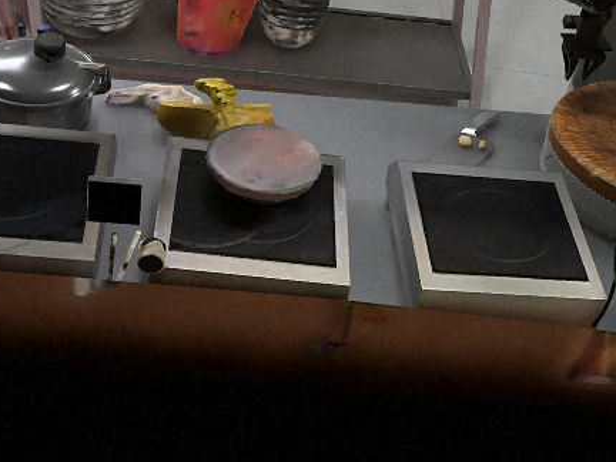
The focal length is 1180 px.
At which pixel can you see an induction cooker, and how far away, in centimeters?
(10,178), 218.5 centimeters

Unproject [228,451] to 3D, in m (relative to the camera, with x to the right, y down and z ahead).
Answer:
(-0.159, 0.443, 2.392)

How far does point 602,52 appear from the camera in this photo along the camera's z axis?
2.632 meters

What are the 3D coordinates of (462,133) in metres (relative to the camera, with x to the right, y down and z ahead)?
(0.358, -0.226, 2.728)

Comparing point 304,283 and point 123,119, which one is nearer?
point 304,283

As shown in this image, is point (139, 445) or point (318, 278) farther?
point (139, 445)

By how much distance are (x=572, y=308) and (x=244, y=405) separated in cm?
65.7

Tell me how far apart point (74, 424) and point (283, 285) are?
1.792 feet

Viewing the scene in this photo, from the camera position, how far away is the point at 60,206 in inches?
84.46

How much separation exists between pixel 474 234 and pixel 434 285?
181 mm

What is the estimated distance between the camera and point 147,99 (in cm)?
263.3

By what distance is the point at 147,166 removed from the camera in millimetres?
2492

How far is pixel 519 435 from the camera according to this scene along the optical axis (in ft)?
7.888

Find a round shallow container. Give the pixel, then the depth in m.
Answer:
(258,168), 2.197 m

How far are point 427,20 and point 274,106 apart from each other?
76.37 inches

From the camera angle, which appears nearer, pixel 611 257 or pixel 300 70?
pixel 611 257

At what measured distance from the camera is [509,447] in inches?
95.53

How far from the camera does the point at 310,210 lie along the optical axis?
2.229 m

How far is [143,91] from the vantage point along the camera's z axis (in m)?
2.643
